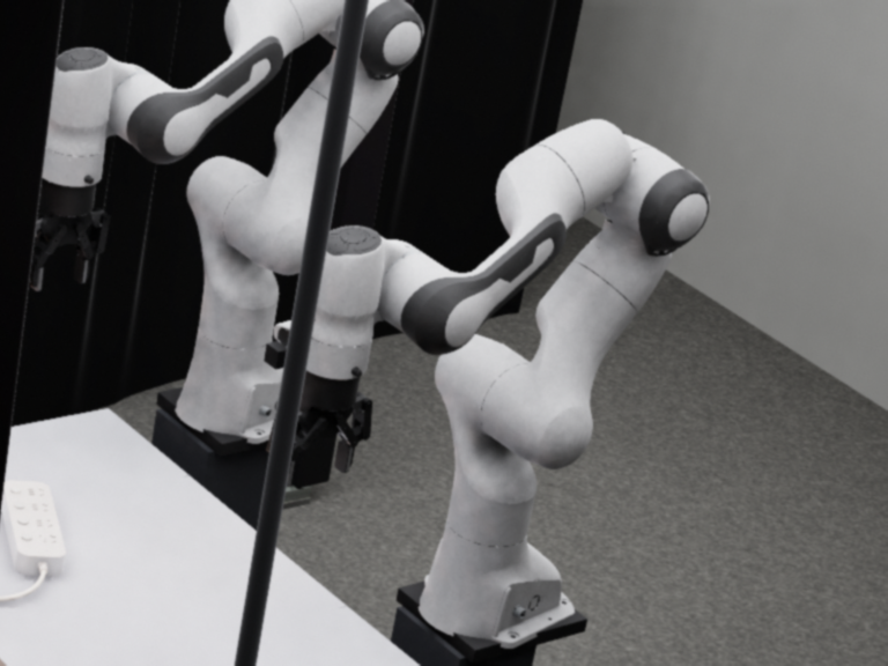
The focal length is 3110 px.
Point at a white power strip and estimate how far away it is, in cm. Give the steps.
Location: (30, 550)
Edge pixels: (7, 534), (58, 522)
Size in the image = sqrt((58 - 7)^2 + (534 - 522)^2) = 52 px
True size ≈ 7.3 cm
Depth = focal length * true size / size in the image = 3110 * 7.3 / 52 = 436.6 cm
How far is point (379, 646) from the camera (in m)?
4.18
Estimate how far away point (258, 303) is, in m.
4.54
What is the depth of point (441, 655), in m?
4.22
